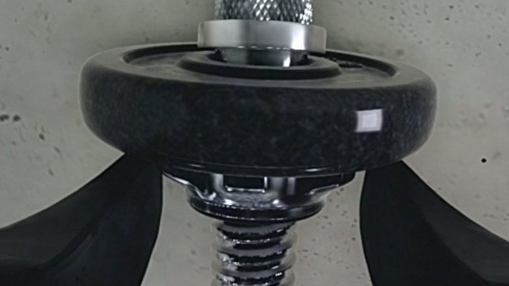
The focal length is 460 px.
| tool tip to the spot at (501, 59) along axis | 5 centimeters |
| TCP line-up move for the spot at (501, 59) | right by 9 centimeters, then up by 2 centimeters |
